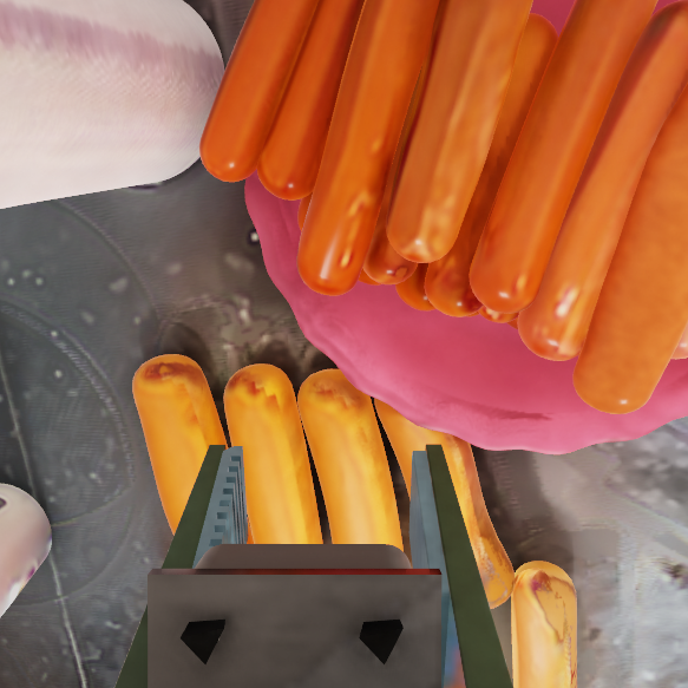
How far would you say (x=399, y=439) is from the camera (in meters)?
0.332

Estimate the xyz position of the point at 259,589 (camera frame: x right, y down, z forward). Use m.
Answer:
(-0.008, 0.023, 0.074)

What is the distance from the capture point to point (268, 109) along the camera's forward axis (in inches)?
10.94

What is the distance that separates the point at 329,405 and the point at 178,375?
0.222 feet

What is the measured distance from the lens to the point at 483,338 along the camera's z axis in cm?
33.6

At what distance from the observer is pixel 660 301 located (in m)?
0.252

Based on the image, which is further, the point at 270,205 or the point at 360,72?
the point at 270,205

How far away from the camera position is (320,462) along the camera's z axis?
346 millimetres

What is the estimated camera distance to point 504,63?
0.811 ft

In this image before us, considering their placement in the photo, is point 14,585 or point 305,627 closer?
point 305,627

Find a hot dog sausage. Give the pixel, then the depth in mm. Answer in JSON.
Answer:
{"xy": [652, 299], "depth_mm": 253}

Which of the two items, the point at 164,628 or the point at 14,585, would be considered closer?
the point at 164,628

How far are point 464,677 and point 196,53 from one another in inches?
9.88

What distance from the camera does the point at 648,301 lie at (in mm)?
253

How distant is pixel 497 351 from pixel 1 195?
19.9cm

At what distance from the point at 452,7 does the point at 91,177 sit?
0.123 metres

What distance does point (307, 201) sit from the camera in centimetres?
29.8

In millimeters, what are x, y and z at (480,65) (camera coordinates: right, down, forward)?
(41, -84, 245)
